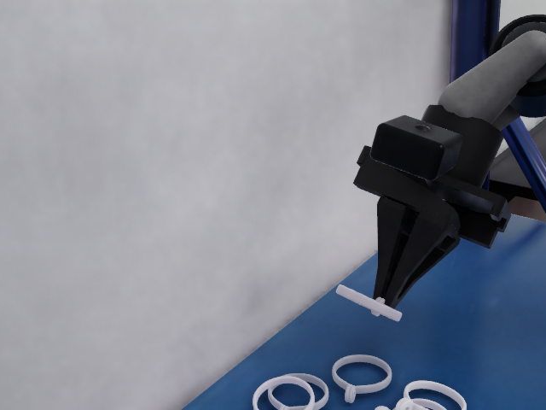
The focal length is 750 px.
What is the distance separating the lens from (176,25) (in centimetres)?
47.1

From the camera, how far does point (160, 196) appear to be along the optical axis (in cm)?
49.4

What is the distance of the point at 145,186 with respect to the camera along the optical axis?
1.577 feet

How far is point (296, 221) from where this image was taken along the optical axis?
0.626 m

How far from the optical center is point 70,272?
44.8 cm

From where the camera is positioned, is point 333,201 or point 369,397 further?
point 333,201

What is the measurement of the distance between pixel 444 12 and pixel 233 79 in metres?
0.322

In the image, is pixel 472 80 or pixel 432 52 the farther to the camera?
pixel 432 52

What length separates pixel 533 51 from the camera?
18.79 inches

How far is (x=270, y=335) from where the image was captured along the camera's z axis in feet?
2.077

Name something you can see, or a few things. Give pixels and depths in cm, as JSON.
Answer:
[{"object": "white plastic ring", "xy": [354, 390], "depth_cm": 54.2}]

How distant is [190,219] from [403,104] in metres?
0.296

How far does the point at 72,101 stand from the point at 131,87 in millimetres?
44

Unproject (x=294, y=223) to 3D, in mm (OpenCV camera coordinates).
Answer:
(18, 15, 625)

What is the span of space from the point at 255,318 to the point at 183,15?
255mm

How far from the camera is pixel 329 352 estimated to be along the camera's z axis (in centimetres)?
60.1

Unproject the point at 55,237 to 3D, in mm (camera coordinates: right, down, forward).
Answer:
(-125, 19, 433)

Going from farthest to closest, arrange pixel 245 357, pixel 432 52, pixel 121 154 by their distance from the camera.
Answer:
pixel 432 52 > pixel 245 357 > pixel 121 154
